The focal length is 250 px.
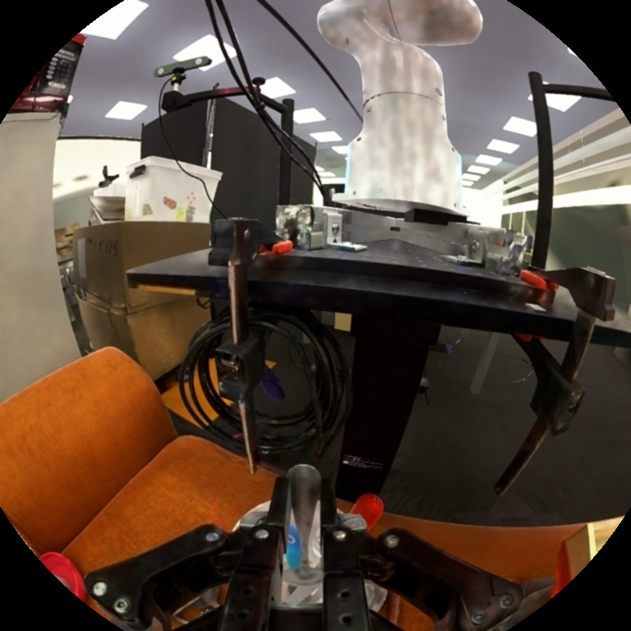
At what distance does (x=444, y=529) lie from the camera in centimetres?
24.7

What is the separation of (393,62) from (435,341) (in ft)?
1.083

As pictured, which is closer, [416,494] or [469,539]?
[469,539]

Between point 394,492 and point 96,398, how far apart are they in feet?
2.792

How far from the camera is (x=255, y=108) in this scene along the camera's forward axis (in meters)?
0.191

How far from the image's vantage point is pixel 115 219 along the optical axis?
35.00 inches

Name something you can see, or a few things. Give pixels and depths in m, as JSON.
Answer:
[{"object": "black cables", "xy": [209, 422], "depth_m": 0.255}]

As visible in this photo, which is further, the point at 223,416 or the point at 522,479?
the point at 522,479

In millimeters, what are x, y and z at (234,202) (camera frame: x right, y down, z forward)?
(-614, -857, 1733)

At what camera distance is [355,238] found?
0.325 meters

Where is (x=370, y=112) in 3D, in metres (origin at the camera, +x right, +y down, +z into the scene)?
(0.066, -0.242, 0.232)

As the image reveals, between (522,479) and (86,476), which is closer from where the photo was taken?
(86,476)

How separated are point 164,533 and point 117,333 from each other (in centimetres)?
105.5

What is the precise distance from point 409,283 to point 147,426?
44.7 cm

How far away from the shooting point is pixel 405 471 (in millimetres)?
748

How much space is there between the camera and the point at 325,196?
0.432 meters

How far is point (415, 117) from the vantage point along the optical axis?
8.07 inches

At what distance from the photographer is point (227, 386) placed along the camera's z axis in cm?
17.7
